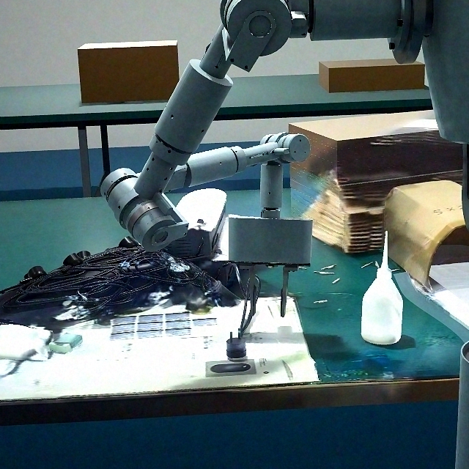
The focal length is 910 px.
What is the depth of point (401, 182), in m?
2.273
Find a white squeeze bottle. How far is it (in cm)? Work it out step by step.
Pixel: (377, 319)
Edges: (380, 344), (384, 280)
Size in pixels = √((384 − 380)² + (344 − 280)²) = 64 px
Real size ≈ 12.1 cm
Distance = focal length × real size / size in pixels = 910 × 12.1 / 64 = 172.0 cm
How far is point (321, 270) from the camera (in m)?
2.123
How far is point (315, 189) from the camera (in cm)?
235.4
